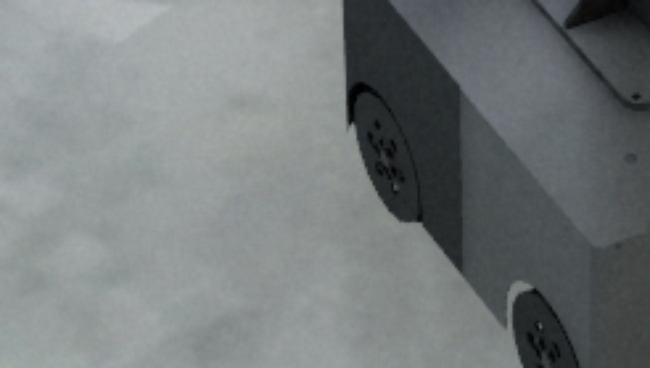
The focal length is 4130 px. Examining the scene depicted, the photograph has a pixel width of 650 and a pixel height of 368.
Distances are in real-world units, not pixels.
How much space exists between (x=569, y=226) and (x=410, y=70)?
0.308 m

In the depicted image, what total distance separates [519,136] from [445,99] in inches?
4.81

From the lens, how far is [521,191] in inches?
148.33

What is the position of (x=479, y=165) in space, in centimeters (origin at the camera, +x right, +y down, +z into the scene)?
(14.4, -1.7, 384.3)

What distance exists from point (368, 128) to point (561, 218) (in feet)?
1.431

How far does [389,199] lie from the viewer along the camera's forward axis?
410.7cm

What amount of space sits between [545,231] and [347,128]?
449 mm

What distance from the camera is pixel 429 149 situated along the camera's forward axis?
3.950 meters

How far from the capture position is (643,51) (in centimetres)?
383.8

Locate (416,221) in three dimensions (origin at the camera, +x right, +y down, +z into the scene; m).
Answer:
(0.090, 0.036, 4.067)

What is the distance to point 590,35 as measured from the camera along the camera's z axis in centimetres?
385.7

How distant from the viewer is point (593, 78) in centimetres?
382.7

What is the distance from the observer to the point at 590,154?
12.295ft

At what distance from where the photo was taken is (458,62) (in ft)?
12.634

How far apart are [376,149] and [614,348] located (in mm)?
448

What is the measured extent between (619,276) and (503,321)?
0.842 feet

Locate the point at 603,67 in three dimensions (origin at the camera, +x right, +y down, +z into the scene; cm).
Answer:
(25.8, -10.8, 382.3)

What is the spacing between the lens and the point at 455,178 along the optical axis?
3.911m
